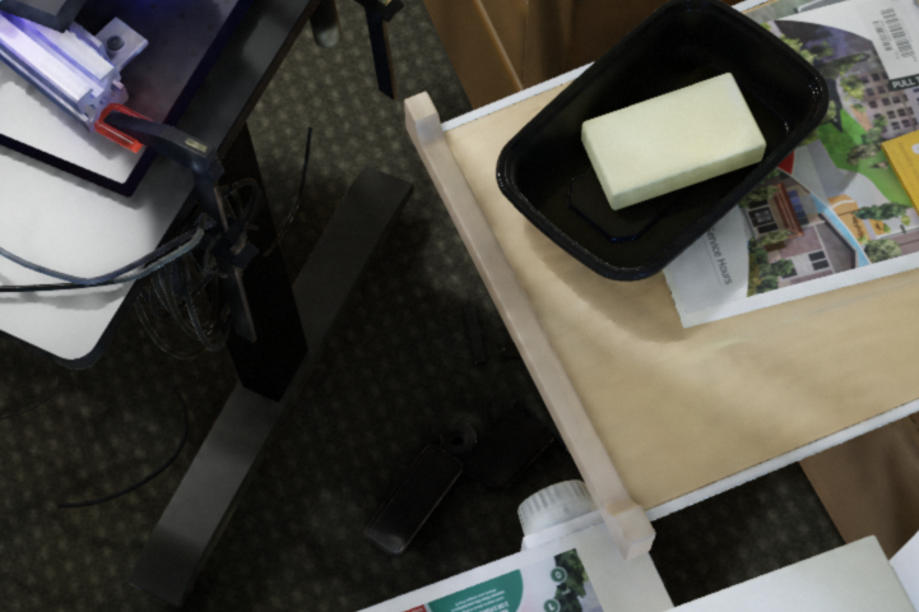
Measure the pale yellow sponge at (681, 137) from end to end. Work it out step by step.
True size ≈ 11.6 cm
Edge pixels: (594, 168), (751, 114)
Size in the image = sqrt((751 - 594)^2 + (168 - 114)^2) = 166 px
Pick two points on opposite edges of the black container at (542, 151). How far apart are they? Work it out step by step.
True size ≈ 22.6 cm
Edge pixels: (550, 239), (773, 33)
Size in the image = sqrt((773 - 550)^2 + (239 - 33)^2) = 304 px
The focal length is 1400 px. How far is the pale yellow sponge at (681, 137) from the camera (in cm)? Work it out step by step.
Distance = focal length * true size / size in the image = 1400 * 11.6 / 166 = 97.8 cm
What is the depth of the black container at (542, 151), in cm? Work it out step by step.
Distance = focal length * true size / size in the image = 1400 * 22.6 / 304 = 104.1 cm
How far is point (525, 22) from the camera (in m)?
1.411
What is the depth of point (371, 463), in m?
1.734
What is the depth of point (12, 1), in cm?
101.5
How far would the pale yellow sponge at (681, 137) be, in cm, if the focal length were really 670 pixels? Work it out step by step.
Distance = focal length * true size / size in the image = 670 * 11.6 / 166 = 46.8 cm
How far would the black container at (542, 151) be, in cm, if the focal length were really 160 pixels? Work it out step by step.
Distance = focal length * true size / size in the image = 160 * 22.6 / 304 = 11.9 cm
